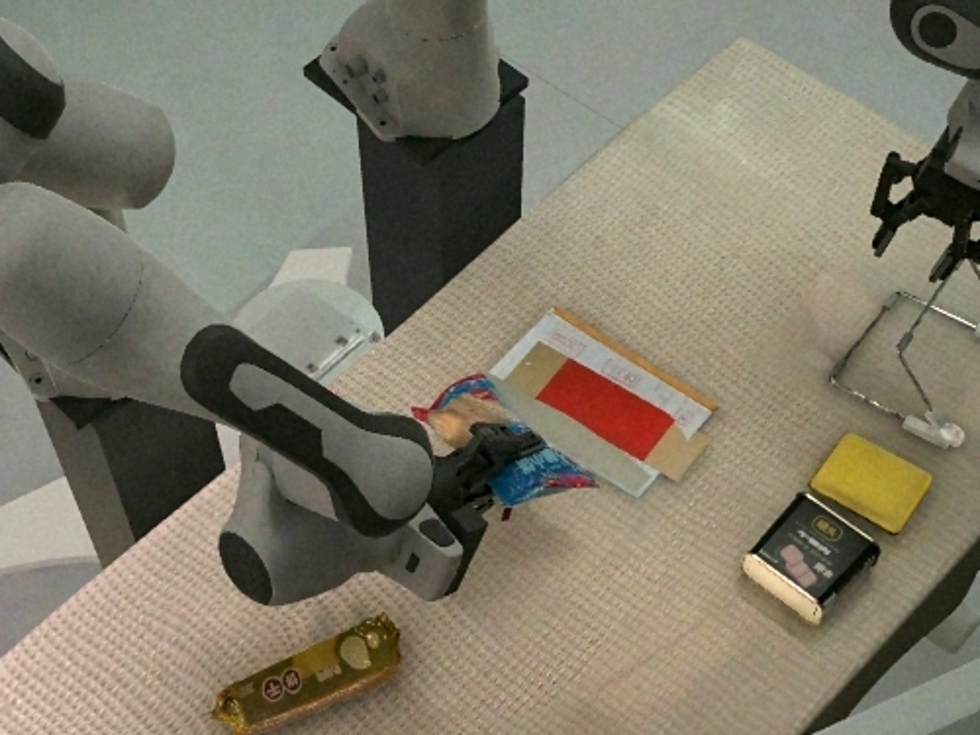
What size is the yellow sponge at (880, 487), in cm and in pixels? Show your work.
True span: about 9.6 cm
Edges: (827, 457), (915, 507)
Span in pixels = sqrt((915 - 827)^2 + (507 - 457)^2) = 101 px
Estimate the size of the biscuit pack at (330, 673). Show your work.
True span: about 17.5 cm
Edges: (228, 723), (399, 640)
Span in pixels = sqrt((399 - 228)^2 + (723 - 640)^2) = 190 px
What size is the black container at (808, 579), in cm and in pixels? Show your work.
True span: about 9.8 cm
Edges: (776, 597), (844, 519)
Span in pixels = sqrt((844 - 776)^2 + (597 - 519)^2) = 103 px
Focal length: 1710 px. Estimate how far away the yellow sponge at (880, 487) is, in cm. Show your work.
Distance from the camera = focal length * true span / span in pixels = 1710 * 9.6 / 101 = 162.5 cm
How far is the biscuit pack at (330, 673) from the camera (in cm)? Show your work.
Distance from the camera = focal length * true span / span in pixels = 1710 * 17.5 / 190 = 157.5 cm
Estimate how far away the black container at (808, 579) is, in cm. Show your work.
Distance from the camera = focal length * true span / span in pixels = 1710 * 9.8 / 103 = 162.7 cm
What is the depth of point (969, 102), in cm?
145.1
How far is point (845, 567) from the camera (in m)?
1.59
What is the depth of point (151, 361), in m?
1.23
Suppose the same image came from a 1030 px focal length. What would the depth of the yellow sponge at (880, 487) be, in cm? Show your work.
Distance from the camera = focal length * true span / span in pixels = 1030 * 9.6 / 101 = 97.9 cm
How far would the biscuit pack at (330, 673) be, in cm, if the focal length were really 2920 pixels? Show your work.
Distance from the camera = focal length * true span / span in pixels = 2920 * 17.5 / 190 = 268.9 cm
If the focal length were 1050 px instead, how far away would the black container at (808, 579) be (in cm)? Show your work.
Distance from the camera = focal length * true span / span in pixels = 1050 * 9.8 / 103 = 99.9 cm
